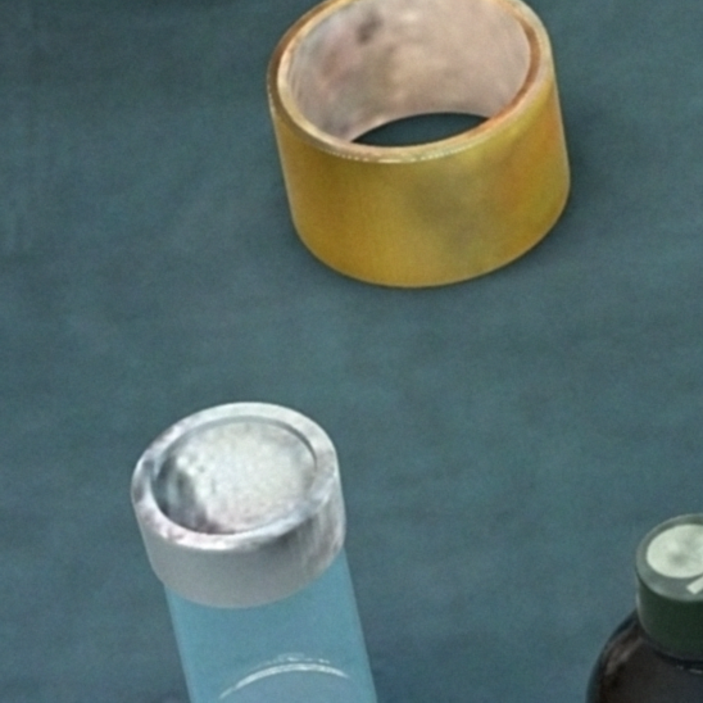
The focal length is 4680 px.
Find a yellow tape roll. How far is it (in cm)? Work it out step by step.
Position in the image: (481, 30)
Endpoints: (281, 158), (559, 102)
Apparent size = √((559 − 281)² + (158 − 102)²) = 284 px
True size ≈ 8.9 cm
Depth = focal length × true size ÷ apparent size = 4680 × 8.9 ÷ 284 = 146.7 cm
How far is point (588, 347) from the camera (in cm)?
145.2
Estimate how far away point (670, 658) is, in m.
1.131
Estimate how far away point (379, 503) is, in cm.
141.0
